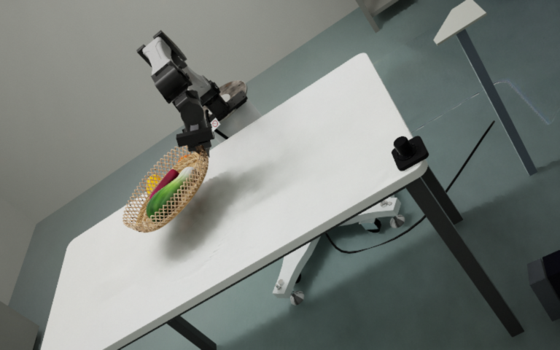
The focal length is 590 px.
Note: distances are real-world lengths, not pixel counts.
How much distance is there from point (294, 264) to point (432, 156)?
720 mm

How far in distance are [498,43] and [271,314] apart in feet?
5.138

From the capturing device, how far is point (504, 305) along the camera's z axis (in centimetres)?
163.2

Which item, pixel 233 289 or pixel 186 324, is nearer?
pixel 186 324

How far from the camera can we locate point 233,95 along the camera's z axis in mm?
2090

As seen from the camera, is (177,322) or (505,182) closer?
(505,182)

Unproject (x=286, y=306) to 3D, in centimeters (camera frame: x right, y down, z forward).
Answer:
(2.5, 52.2, 234.3)

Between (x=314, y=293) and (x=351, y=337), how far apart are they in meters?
0.285

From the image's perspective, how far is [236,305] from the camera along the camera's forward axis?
252.0 centimetres

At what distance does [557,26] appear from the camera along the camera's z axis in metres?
2.506

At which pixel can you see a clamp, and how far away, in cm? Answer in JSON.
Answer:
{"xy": [415, 149], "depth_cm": 130.2}

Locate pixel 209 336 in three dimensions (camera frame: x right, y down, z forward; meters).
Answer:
(-0.296, 0.680, 2.488)

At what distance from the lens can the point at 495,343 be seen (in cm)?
174.0

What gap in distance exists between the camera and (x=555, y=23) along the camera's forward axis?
252.7cm

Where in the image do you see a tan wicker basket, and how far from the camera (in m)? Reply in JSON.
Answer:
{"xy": [187, 161], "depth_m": 1.727}

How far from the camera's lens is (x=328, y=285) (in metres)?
2.285

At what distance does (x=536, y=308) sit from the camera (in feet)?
5.703

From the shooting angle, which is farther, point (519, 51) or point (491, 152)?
point (519, 51)

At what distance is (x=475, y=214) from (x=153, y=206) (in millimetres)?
1160
